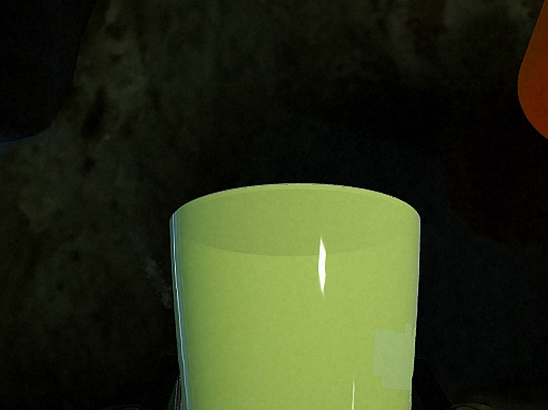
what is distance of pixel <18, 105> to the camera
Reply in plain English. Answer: Its depth is about 28.1 centimeters.
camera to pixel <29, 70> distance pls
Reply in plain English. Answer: Roughly 27.8 centimeters from the viewpoint.
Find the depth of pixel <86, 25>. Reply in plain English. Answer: It's 30.9 centimeters away.
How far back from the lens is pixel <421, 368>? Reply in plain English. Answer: 19.0 centimeters or so.
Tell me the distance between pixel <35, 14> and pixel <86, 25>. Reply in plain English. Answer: approx 3.9 centimeters
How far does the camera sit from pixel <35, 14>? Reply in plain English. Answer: The camera is 27.1 centimeters from pixel <35, 14>.
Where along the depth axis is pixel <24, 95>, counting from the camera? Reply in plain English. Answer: It's 28.1 centimeters away.
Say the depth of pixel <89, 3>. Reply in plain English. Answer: Estimated at 30.3 centimeters.
